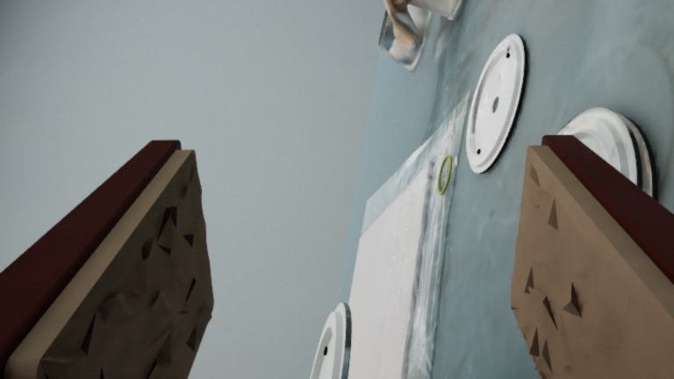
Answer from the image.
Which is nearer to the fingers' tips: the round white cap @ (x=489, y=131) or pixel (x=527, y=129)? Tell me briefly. Pixel (x=527, y=129) — that one's closer.
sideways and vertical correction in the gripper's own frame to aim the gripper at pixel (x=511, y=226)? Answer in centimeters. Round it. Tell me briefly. Shift 9 centimeters to the right and 12 centimeters down.
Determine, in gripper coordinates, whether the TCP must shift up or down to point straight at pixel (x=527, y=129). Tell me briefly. It's down.
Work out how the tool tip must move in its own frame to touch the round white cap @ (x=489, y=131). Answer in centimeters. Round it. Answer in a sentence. The gripper should go 9 centimeters to the right, 9 centimeters down and 32 centimeters forward.
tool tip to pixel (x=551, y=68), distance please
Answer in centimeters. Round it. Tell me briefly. It measures 28 centimeters.
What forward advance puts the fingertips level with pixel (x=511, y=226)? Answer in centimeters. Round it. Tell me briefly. 23 centimeters forward.
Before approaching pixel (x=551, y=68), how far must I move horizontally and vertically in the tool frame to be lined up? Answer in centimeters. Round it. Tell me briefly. Go 11 centimeters to the right and 3 centimeters down.
